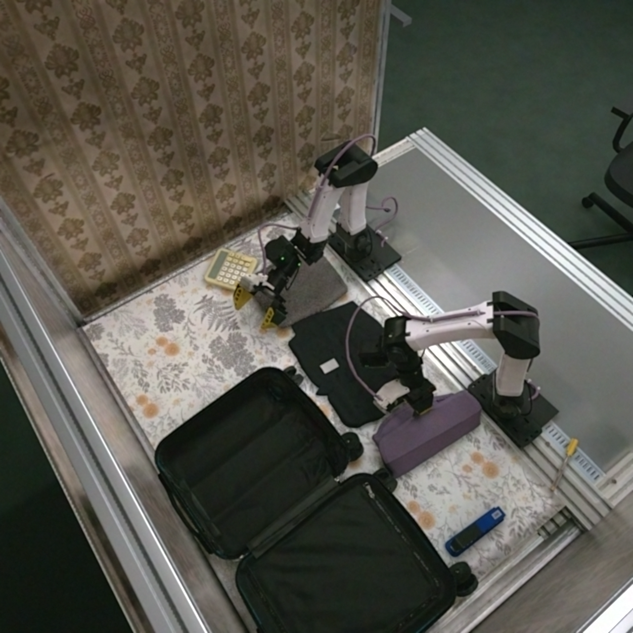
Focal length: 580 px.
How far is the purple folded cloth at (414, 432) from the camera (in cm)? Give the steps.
Real span ≈ 26.8 cm
Endpoints: (380, 455), (472, 395)
Span in pixels = √((472 − 380)² + (455 − 395)²) = 110 px
Distance = focal length × real span ÷ span in pixels = 580 × 26.8 ÷ 110 = 141.3 cm
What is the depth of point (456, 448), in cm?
142.3
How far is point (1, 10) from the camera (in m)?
1.013
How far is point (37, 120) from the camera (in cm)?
119.2
